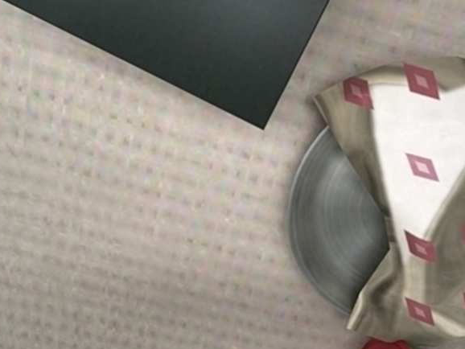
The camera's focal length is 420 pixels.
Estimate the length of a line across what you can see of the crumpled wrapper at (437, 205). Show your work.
Real size ≈ 14.5 cm
Edges: (416, 59), (457, 339)
Size in pixels = √((457 − 416)² + (339 − 59)²) = 283 px
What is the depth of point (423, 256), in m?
0.202
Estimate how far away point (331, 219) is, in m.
0.241
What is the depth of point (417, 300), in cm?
22.2
